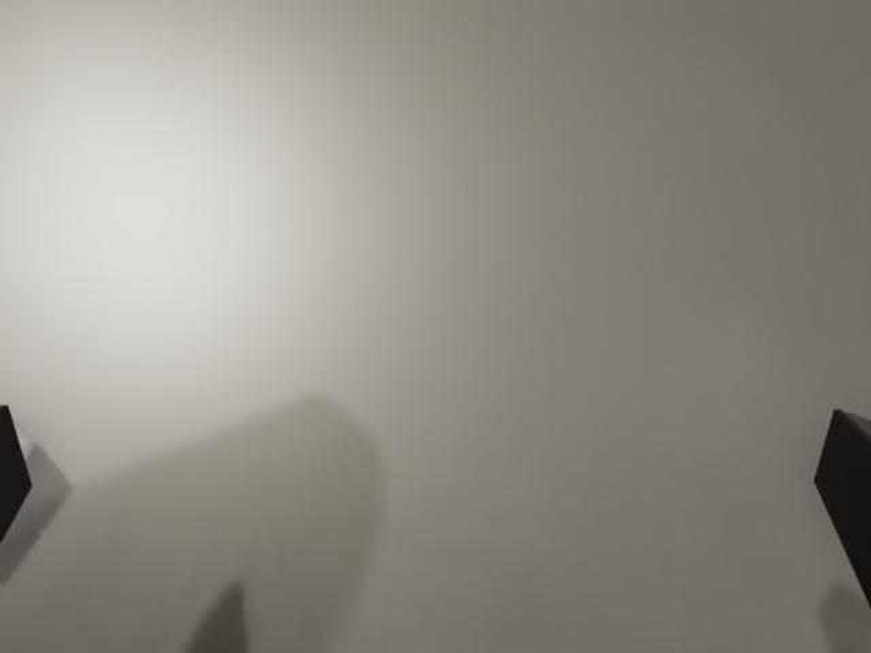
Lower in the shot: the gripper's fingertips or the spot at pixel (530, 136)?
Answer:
The gripper's fingertips.
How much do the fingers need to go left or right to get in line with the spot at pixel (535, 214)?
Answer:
0.7 inches to the right.
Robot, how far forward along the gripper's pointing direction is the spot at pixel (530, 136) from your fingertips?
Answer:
2.9 inches.
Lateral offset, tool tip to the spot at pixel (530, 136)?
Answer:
0.7 inches to the right.
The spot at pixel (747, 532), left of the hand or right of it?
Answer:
Right.
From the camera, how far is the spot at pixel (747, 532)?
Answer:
5.8 inches.
